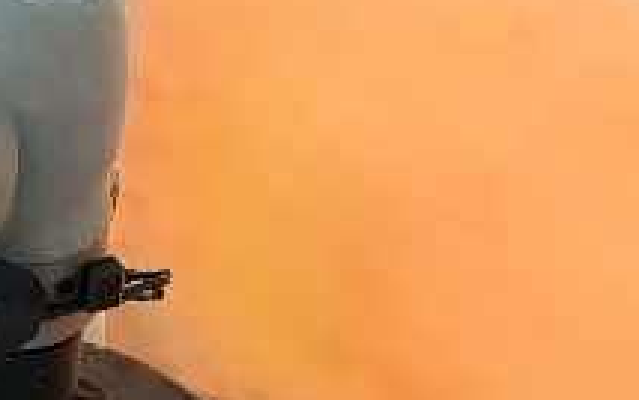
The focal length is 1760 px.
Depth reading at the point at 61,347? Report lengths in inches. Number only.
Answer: 30.9
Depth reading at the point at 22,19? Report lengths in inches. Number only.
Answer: 26.4
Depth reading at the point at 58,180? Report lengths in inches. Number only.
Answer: 28.1
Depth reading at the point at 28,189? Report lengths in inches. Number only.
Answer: 28.0
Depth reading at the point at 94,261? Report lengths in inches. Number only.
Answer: 29.7
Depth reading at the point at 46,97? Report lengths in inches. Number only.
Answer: 27.1
